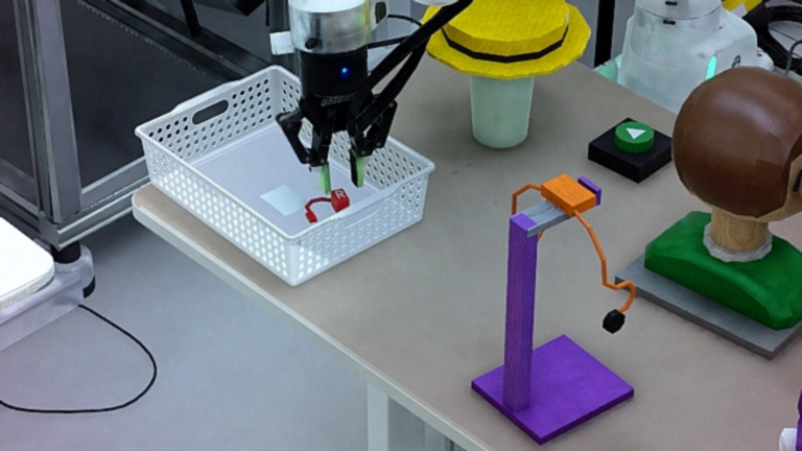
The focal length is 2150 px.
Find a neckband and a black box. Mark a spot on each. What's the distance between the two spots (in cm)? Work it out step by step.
Neckband: pixel (566, 196), depth ≈ 204.2 cm
Black box: pixel (636, 140), depth ≈ 250.3 cm
Offset in the image plane ≈ 13.8 cm
Depth offset = 250.3 - 204.2 = 46.1 cm
Distance = sqrt(offset in the image plane^2 + depth offset^2) = sqrt(13.8^2 + 46.1^2) = 48.1 cm
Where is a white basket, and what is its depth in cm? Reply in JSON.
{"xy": [258, 193], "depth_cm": 247.9}
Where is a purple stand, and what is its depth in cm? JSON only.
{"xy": [539, 398], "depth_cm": 217.4}
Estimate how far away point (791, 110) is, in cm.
216.2
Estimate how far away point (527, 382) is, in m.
2.142
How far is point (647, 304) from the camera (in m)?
2.317
